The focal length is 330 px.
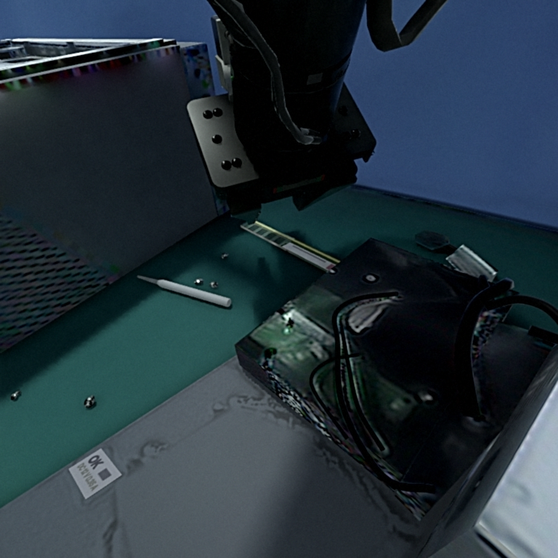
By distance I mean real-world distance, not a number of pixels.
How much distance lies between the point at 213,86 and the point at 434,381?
0.297 meters

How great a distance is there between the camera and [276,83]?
0.108 metres

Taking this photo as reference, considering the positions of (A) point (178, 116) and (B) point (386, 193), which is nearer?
(A) point (178, 116)

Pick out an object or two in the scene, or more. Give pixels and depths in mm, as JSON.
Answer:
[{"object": "memory stick", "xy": [263, 229], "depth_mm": 339}]

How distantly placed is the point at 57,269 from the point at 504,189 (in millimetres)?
388

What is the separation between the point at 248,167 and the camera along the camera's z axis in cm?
18.8

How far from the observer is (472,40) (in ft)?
0.850

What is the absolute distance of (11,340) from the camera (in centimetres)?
24.8

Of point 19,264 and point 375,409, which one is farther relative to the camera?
point 19,264

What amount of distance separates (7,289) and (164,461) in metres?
0.170

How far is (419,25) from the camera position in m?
0.158

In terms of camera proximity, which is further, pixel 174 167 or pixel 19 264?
pixel 174 167

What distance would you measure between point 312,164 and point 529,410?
0.498 feet

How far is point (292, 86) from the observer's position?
143mm

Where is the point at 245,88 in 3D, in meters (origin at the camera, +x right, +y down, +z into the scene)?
(-0.015, -0.088, 0.154)

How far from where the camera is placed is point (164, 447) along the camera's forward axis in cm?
17.7

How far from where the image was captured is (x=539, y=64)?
244 millimetres

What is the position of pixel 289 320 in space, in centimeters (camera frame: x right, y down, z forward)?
(0.7, 2.6, 20.8)
